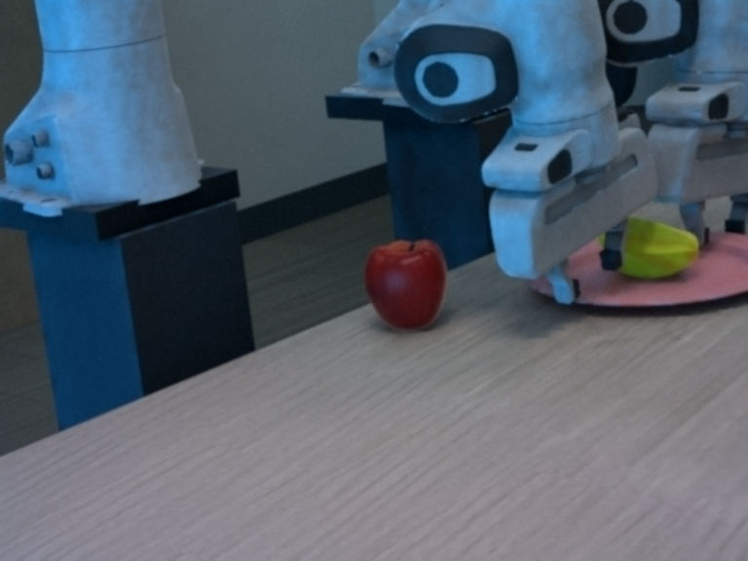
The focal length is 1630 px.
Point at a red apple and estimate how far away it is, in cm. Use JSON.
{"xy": [404, 270], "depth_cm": 144.2}
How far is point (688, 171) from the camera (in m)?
1.52
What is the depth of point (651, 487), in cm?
108.8
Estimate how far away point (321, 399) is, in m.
1.32
